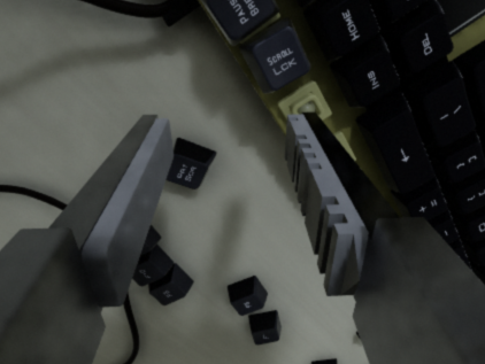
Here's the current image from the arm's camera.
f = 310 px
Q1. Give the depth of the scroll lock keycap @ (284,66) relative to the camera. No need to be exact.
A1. 9 centimetres

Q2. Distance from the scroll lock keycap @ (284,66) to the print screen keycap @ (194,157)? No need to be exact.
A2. 5 centimetres

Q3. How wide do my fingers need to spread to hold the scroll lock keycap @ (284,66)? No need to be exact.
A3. 2 centimetres

